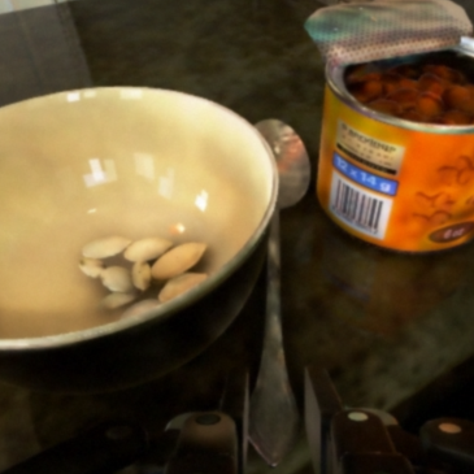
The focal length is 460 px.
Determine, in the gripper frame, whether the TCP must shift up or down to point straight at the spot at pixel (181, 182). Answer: You'd move up.
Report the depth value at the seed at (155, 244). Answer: About 7.2 inches from the camera.
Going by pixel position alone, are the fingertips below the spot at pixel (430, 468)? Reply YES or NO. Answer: NO.
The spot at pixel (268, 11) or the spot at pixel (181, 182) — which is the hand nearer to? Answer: The spot at pixel (181, 182), it's closer.
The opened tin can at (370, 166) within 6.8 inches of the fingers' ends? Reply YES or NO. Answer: YES
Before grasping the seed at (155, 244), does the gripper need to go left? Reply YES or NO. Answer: YES
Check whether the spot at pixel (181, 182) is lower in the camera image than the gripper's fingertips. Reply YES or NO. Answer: NO.
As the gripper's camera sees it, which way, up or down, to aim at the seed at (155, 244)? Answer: In the picture, up.
